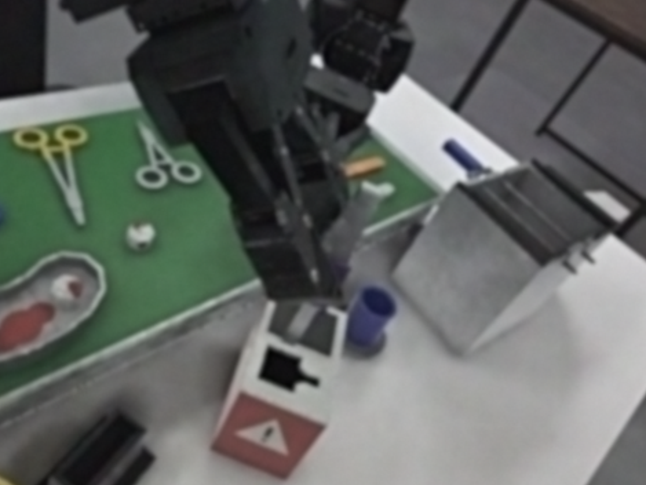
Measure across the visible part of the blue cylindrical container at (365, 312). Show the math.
Real size ≈ 6.7 cm
Edges: (351, 356), (375, 285)
Size in pixels = √((375 - 351)² + (356 - 285)²) = 75 px
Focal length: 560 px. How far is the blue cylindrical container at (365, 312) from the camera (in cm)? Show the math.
Depth = focal length × real size / size in pixels = 560 × 6.7 / 75 = 50.0 cm
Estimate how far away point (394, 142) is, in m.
0.809
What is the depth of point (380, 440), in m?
0.451
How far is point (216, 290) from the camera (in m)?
0.427
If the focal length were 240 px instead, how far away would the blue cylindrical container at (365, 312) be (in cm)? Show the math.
Depth = focal length × real size / size in pixels = 240 × 6.7 / 75 = 21.4 cm
